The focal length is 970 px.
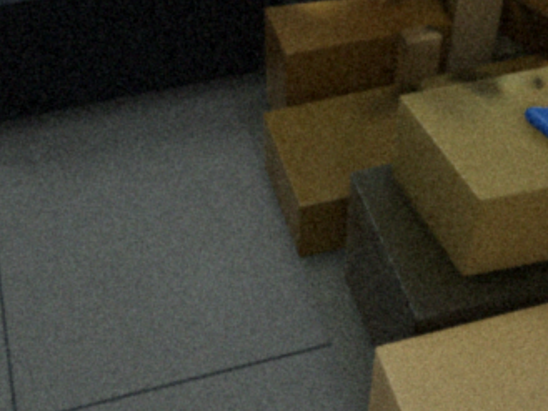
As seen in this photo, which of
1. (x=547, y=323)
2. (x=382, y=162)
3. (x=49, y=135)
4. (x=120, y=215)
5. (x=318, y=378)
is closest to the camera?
(x=547, y=323)

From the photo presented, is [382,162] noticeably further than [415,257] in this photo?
Yes

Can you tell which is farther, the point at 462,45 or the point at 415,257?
the point at 462,45

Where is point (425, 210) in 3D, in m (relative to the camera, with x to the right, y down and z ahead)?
(0.170, 0.006, 1.084)

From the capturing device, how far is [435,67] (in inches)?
55.00

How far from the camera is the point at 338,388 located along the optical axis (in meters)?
1.200

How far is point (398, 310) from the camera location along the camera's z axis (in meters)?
1.078

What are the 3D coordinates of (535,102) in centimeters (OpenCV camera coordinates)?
(28.4, -11.2, 104.2)

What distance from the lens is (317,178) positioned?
4.204ft

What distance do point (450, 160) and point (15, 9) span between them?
2.202 feet

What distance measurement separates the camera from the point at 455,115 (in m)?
1.032

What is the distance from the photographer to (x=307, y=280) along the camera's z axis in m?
1.308

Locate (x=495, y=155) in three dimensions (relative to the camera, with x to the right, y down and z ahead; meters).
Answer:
(0.227, -0.051, 0.987)

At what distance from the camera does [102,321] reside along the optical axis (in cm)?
127.1

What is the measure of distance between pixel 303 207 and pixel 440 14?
0.373 m

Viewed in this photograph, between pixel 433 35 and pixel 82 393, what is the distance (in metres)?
0.677

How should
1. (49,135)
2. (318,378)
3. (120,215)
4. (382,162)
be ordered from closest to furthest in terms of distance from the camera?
(318,378) → (382,162) → (120,215) → (49,135)

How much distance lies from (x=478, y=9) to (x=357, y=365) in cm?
54.2

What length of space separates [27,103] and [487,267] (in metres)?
0.762

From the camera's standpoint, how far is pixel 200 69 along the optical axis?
1498mm

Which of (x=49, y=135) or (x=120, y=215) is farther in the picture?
(x=49, y=135)

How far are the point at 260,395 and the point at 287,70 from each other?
0.459m

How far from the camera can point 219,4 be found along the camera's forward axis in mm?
1417
